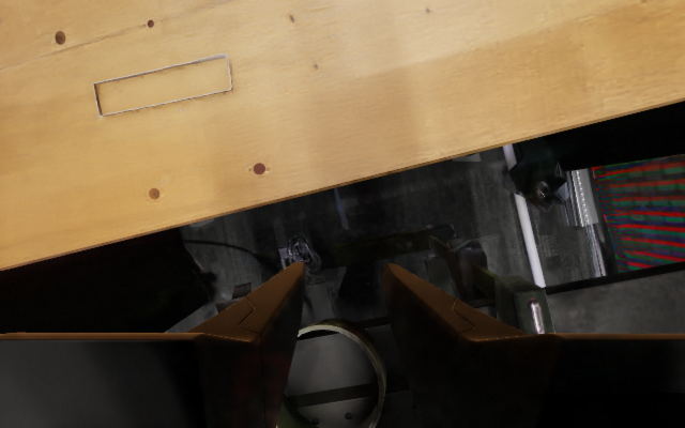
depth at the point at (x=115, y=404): 35 millimeters
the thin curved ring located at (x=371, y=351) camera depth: 194 millimeters
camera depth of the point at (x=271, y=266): 1087 millimeters
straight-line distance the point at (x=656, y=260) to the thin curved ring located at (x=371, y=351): 1003 millimeters
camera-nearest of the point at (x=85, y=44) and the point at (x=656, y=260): the point at (x=85, y=44)
